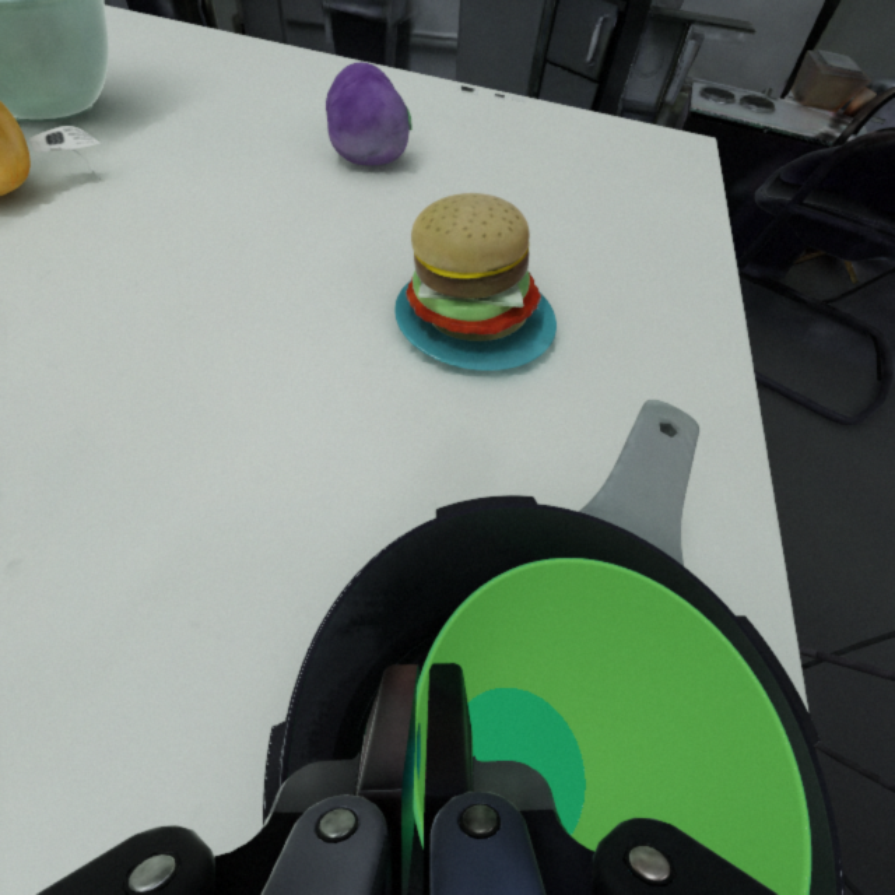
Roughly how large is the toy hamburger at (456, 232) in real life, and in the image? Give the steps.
Actual size ≈ 6.5 cm
Endpoints: (411, 232), (530, 232)
Apparent size = 530 − 411 = 119 px
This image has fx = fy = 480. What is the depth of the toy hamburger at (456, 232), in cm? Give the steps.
Distance = focal length × actual size / apparent size = 480 × 6.5 / 119 = 26.2 cm
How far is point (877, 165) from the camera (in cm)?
117.9
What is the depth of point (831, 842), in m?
0.095
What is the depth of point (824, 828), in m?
0.097
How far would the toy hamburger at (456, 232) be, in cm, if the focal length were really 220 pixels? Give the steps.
Distance = focal length × actual size / apparent size = 220 × 6.5 / 119 = 12.0 cm
